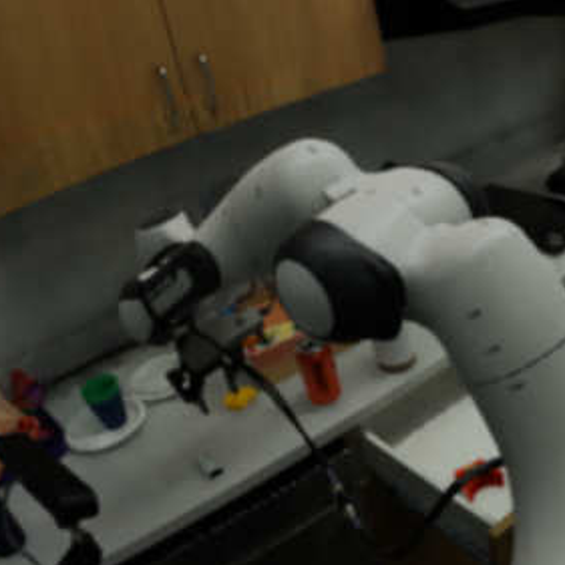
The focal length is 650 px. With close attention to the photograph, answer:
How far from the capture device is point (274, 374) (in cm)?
126.2

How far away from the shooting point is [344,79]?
1.276 metres

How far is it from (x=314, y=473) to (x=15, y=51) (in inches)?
34.73

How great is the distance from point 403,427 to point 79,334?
2.528 ft

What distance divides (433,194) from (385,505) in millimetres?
919

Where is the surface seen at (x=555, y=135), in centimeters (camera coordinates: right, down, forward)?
(97.3, -53.0, 213.9)

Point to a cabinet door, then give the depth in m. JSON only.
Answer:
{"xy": [280, 7], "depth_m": 1.161}

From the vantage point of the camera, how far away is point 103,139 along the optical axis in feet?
3.511

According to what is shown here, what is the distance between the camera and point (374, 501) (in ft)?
4.126

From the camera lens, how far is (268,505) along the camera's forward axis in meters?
1.084

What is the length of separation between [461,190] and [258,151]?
110.9 centimetres

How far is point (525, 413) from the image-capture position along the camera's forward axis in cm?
44.7

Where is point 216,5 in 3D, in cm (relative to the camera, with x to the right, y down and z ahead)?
(-12.5, -50.1, 109.9)

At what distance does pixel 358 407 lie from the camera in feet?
3.764

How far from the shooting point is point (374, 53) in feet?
4.247
